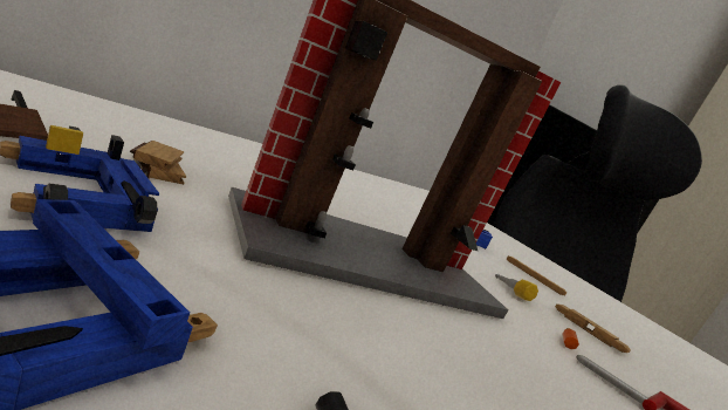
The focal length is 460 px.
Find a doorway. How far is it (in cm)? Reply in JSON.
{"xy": [273, 212], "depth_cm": 35.1}
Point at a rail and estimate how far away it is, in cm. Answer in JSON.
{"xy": [59, 220], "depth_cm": 19.0}
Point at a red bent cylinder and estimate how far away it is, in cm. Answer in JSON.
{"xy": [650, 405], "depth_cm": 30.8}
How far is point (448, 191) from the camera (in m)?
0.379
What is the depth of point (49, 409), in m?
0.142
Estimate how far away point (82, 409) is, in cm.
14.6
